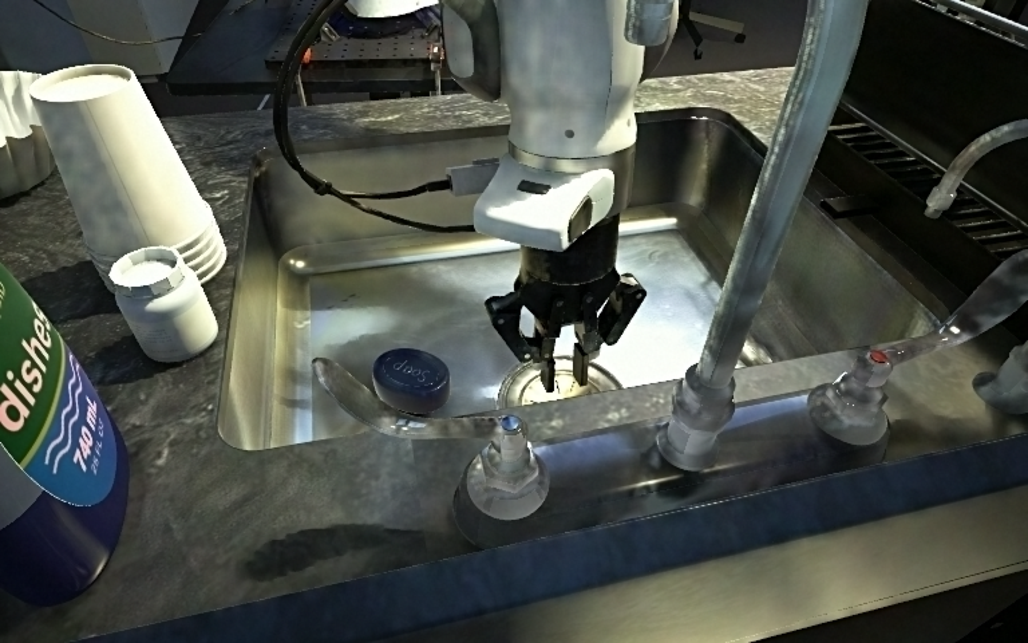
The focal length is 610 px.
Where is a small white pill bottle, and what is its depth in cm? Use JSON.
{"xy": [165, 328], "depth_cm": 38.5}
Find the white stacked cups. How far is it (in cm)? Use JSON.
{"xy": [138, 162], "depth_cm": 39.8}
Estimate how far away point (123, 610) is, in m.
0.291
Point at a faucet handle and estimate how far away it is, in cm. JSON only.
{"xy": [1008, 287], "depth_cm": 33.7}
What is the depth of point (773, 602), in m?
0.265
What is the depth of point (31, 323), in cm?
26.4
